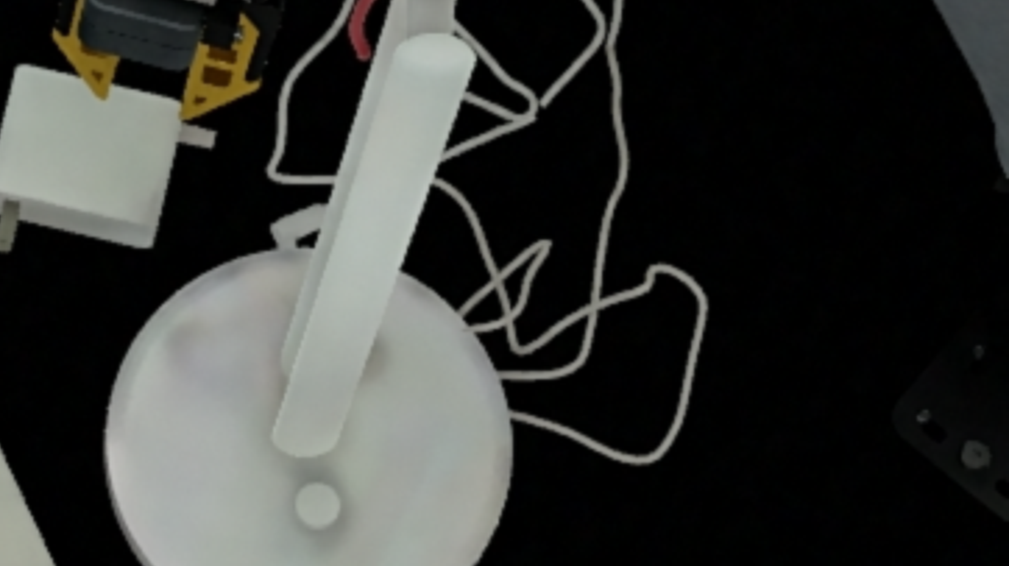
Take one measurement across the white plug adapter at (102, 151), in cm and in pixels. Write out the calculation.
Real size: about 5.7 cm
Endpoints: (84, 233), (118, 86)
Size in pixels = sqrt((118 - 84)^2 + (233 - 86)^2) = 151 px
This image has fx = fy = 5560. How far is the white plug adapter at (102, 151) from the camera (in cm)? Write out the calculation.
Depth = focal length * real size / size in pixels = 5560 * 5.7 / 151 = 209.9 cm
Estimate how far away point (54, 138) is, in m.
2.072
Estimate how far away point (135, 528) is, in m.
2.051
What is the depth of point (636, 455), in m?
2.085
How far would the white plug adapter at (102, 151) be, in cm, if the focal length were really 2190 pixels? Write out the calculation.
Depth = focal length * real size / size in pixels = 2190 * 5.7 / 151 = 82.7 cm
